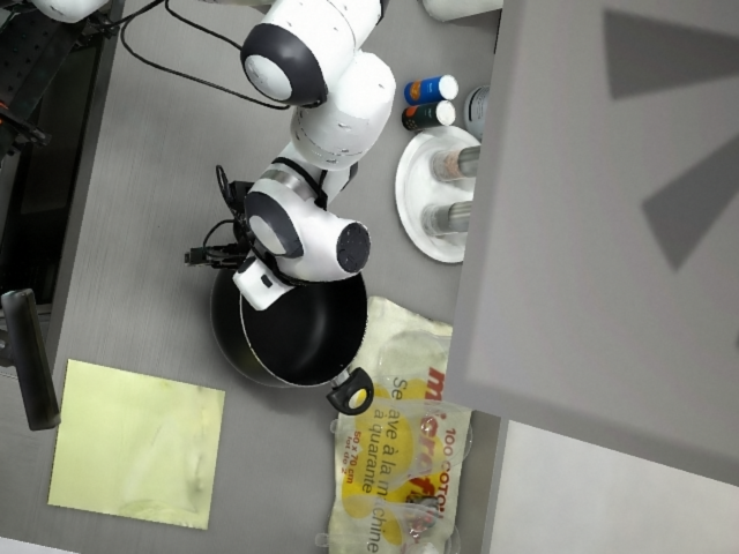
Calculate the distance from the black shaker located at column 432, row 118 to the blue shaker located at column 441, row 90.

0.05 m

Compute the depth of the grinder located at column 440, row 211 in camera coordinates.

3.58 m

Where along the depth axis is the yellow sheet located at column 127, row 431, counting from the camera?

3.23 m

How far does the camera sit from the black shaker located at column 432, row 118?

3.54 m

